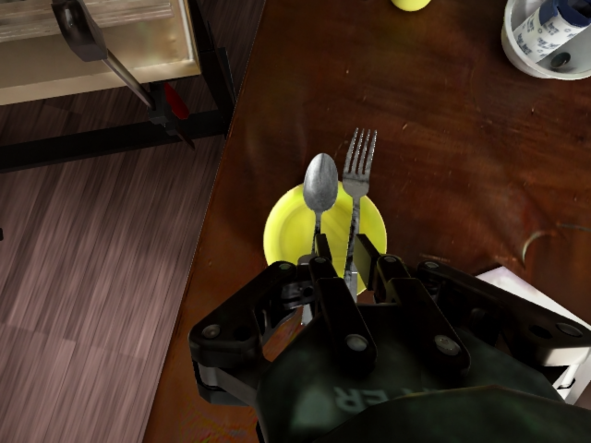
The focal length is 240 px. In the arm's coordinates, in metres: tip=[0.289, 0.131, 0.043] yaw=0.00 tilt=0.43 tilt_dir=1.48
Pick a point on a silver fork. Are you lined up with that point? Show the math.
Silver fork: at (359, 186)
Spot straight below the gripper: (318, 243)
Offset right in the image: about 0.035 m
Offset up in the image: about 0.056 m
Image right, in the arm's axes = (cos(yaw), sin(yaw)) = (cos(0.00), sin(0.00)) = (1.000, 0.000)
Image up, in the arm's axes = (-sin(yaw), cos(yaw)) = (0.000, 1.000)
Move = offset right * image right + offset up * image up = 0.035 * (1.000, 0.000) + 0.056 * (0.000, 1.000) = (0.035, 0.056) m
Target = tip + move = (0.289, 0.131) + (0.035, 0.056) = (0.324, 0.187) m
Distance to move = sqrt(0.035^2 + 0.056^2) = 0.066 m
Lined up (within 0.02 m)? 0.066 >= 0.02, so no
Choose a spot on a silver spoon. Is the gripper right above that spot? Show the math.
Silver spoon: at (322, 194)
Spot straight below the gripper: (318, 243)
Offset right in the image: about 0.000 m
Offset up in the image: about 0.049 m
Image right, in the arm's axes = (cos(yaw), sin(yaw)) = (cos(0.00), sin(0.00)) = (1.000, 0.000)
Image up, in the arm's axes = (-sin(yaw), cos(yaw)) = (0.000, 1.000)
Move = offset right * image right + offset up * image up = 0.000 * (1.000, 0.000) + 0.049 * (0.000, 1.000) = (0.000, 0.049) m
Target = tip + move = (0.289, 0.131) + (0.000, 0.049) = (0.289, 0.180) m
Distance to move = sqrt(0.000^2 + 0.049^2) = 0.049 m
Lined up (within 0.02 m)? 0.049 >= 0.02, so no
